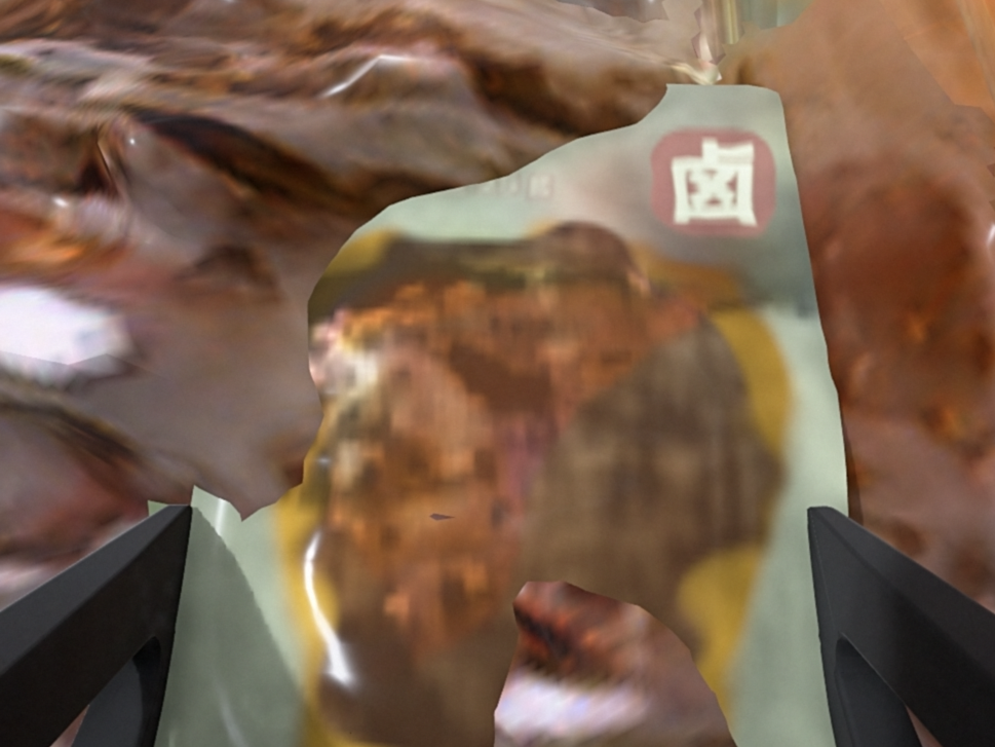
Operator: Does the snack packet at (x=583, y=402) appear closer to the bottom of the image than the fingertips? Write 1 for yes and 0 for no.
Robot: 0
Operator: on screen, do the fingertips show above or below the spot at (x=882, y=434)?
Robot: below
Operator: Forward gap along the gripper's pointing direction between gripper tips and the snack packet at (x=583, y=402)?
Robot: 0.006 meters
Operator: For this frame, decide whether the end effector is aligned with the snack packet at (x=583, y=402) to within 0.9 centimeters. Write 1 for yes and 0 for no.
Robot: 0
